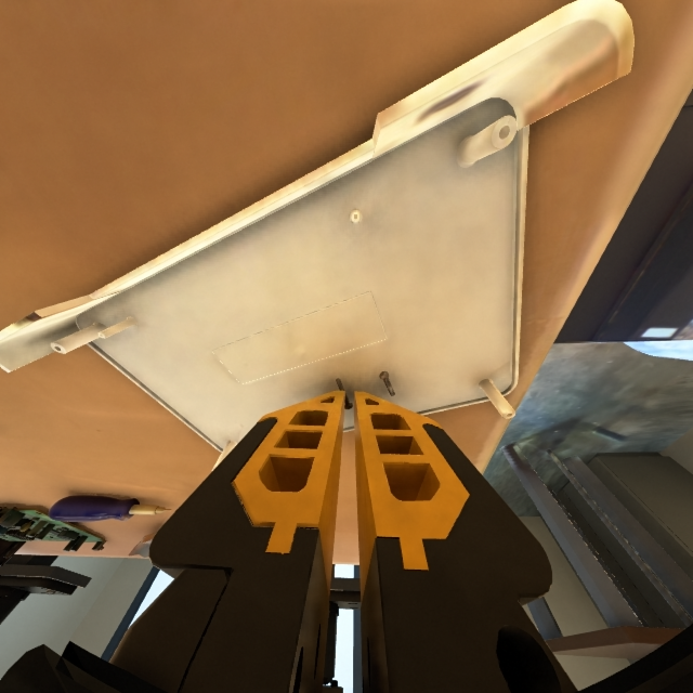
gripper-frame offset to the green circuit board near (21, 520)? Roughly is fine.
Answer:
left: 33 centimetres, down: 19 centimetres, forward: 1 centimetre
